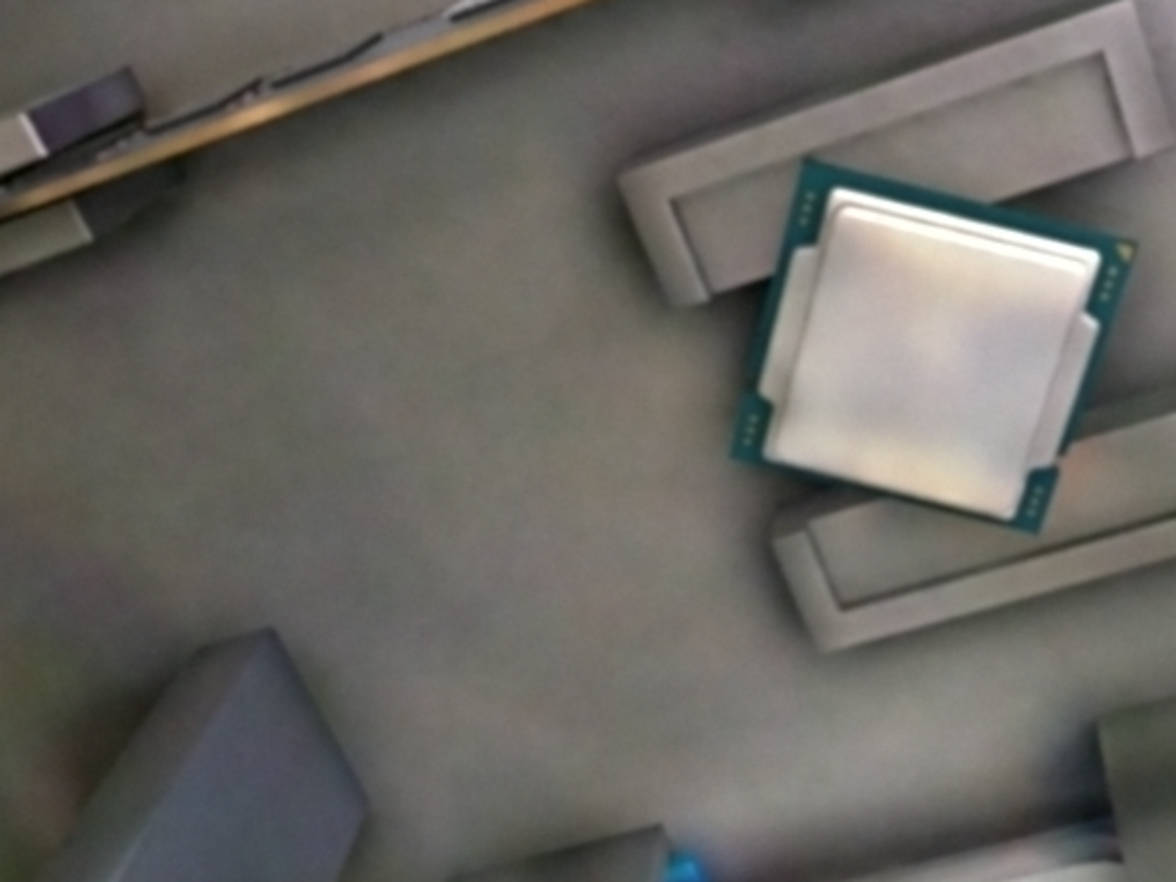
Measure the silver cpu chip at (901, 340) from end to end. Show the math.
True size ≈ 3.7 cm
Endpoints: (766, 307), (1089, 388)
Apparent size = √((1089 - 766)² + (388 - 307)²) = 333 px
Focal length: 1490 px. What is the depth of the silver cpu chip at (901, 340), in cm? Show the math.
Distance = focal length × true size / apparent size = 1490 × 3.7 / 333 = 16.6 cm
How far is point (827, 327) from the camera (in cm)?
16.4
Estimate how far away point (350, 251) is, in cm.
17.7
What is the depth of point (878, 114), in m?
0.157
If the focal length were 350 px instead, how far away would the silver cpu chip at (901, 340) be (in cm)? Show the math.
Distance = focal length × true size / apparent size = 350 × 3.7 / 333 = 3.9 cm
